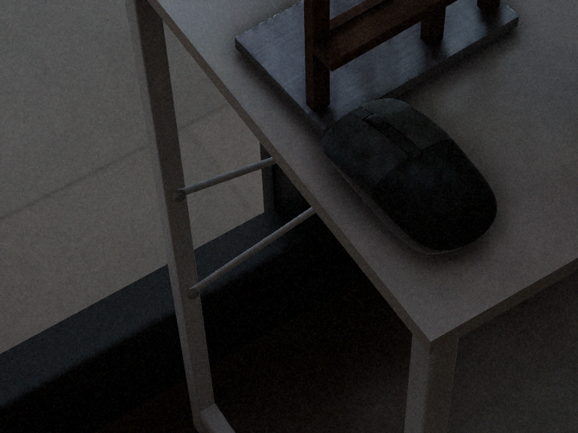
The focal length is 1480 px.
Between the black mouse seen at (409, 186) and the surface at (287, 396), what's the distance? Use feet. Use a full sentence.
The distance of the black mouse seen at (409, 186) from the surface at (287, 396) is about 2.7 ft.

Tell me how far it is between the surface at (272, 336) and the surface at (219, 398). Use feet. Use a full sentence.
The surface at (272, 336) and the surface at (219, 398) are 0.3 ft apart.

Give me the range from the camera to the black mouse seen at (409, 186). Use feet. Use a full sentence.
The black mouse seen at (409, 186) has a depth from the camera of 2.7 ft.

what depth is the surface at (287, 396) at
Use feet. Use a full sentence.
Judging by eye, the surface at (287, 396) is 5.3 ft from the camera.

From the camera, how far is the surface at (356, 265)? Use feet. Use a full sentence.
The estimated depth of the surface at (356, 265) from the camera is 5.5 ft.

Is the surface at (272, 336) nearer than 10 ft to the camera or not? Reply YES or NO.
YES

